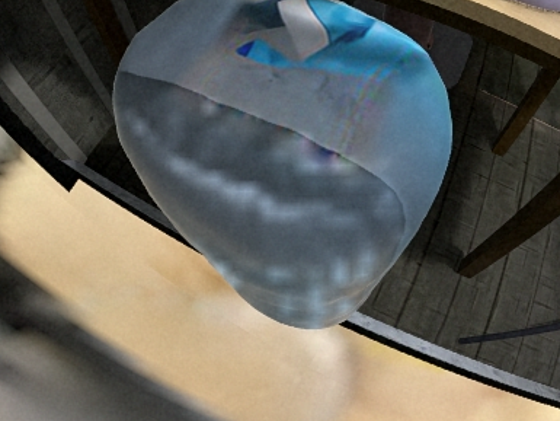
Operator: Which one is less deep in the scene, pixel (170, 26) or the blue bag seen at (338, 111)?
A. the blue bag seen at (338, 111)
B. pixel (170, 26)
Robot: A. the blue bag seen at (338, 111)
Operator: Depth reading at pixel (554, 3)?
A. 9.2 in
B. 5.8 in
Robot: A. 9.2 in
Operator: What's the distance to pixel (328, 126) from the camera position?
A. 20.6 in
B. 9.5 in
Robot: B. 9.5 in
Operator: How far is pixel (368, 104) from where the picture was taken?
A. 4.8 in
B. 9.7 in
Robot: B. 9.7 in
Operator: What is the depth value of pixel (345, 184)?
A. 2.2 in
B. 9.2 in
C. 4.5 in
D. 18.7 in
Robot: B. 9.2 in
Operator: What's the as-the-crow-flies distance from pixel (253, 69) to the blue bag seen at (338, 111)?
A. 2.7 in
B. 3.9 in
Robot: A. 2.7 in
